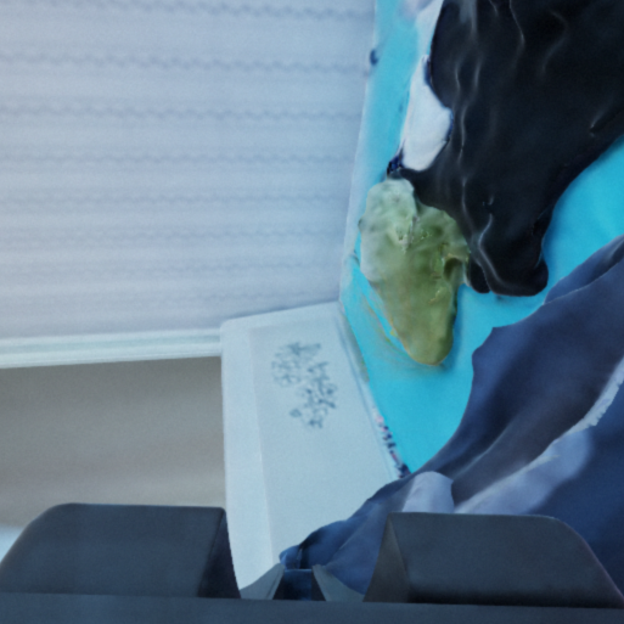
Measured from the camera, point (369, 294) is 1.402 meters away.
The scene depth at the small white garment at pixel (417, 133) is 0.939 meters.
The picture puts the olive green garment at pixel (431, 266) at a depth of 0.818 meters.
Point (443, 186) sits 0.856 meters from the camera.
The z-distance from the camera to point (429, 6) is 0.953 meters.
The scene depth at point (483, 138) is 0.729 meters.
